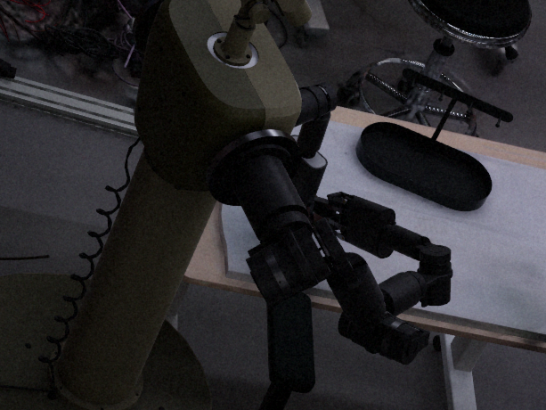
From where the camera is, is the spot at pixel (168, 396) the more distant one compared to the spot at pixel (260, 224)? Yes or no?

Yes.

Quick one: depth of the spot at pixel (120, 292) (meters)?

3.96 m.

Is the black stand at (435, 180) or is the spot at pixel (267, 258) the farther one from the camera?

The black stand at (435, 180).

